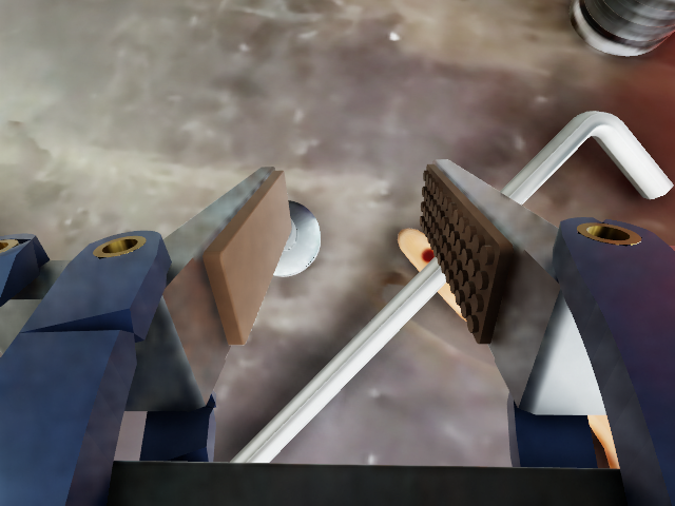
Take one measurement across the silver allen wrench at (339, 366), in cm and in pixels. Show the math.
Physical span ~ 1.0 cm
Opposite edges: (332, 359), (351, 378)
Span in pixels = sqrt((351 - 332)**2 + (378 - 359)**2) = 27 px
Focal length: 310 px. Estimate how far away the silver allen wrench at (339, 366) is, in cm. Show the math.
Depth = focal length * physical span / span in pixels = 310 * 1.0 / 27 = 11.5 cm
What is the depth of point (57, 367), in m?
0.023
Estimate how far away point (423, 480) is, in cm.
2.0
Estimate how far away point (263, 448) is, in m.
0.118
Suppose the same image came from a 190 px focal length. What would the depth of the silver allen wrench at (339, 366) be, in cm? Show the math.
Depth = focal length * physical span / span in pixels = 190 * 1.0 / 27 = 7.0 cm
